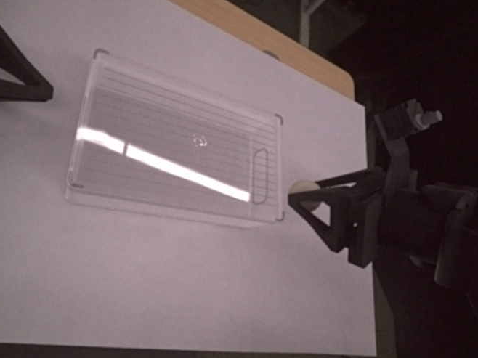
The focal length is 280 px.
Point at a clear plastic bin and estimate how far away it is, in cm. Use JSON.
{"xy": [179, 155], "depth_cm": 30.7}
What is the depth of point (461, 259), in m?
0.197
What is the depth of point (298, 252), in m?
0.455
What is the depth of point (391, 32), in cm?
153.9
